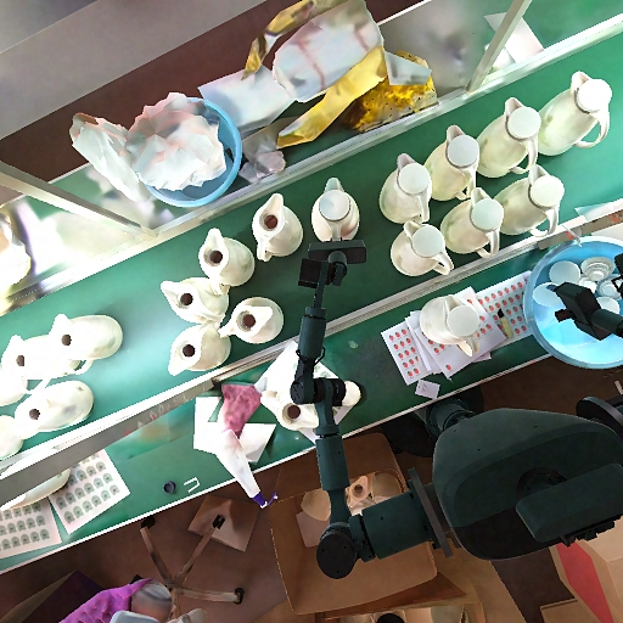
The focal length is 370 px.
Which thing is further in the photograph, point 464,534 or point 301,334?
point 301,334

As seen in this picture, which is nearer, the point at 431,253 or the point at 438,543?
the point at 438,543

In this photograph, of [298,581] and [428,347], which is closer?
[428,347]

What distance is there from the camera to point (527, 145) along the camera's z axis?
3.346 feet

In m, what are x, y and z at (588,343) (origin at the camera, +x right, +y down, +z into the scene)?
(0.871, 0.101, 1.176)

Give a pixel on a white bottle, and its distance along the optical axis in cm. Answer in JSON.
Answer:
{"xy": [235, 465], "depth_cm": 119.5}

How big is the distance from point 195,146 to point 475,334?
0.952m

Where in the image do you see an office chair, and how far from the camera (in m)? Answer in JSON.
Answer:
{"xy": [163, 601], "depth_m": 1.533}

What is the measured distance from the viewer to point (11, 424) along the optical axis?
1316 millimetres

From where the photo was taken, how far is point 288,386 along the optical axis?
1140 mm

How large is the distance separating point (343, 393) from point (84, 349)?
81.8cm

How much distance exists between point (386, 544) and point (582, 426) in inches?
16.36

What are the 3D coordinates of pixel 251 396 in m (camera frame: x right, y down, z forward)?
(-0.203, 0.285, 1.259)

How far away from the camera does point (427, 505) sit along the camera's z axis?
2.260 feet

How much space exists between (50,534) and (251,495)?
77.2 cm

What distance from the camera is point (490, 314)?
3.966 ft

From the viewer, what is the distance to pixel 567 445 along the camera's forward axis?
645 millimetres

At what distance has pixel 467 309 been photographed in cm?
100.7

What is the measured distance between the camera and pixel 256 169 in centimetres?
127.3

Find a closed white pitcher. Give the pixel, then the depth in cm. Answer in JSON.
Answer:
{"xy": [403, 248], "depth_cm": 108.3}
